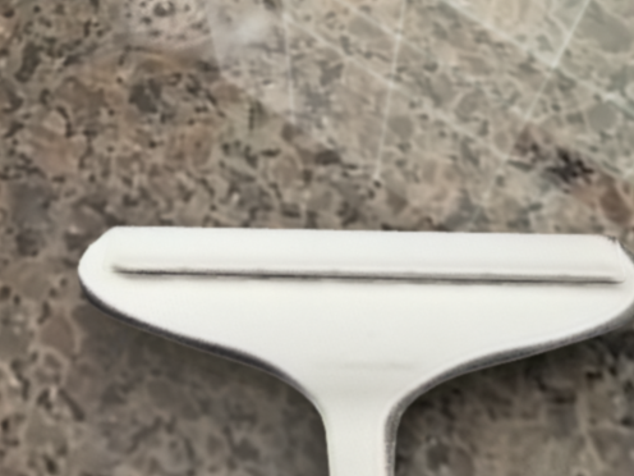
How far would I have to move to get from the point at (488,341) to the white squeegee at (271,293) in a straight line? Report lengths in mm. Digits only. 52
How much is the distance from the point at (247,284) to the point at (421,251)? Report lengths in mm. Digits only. 43
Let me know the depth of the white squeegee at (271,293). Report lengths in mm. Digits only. 175
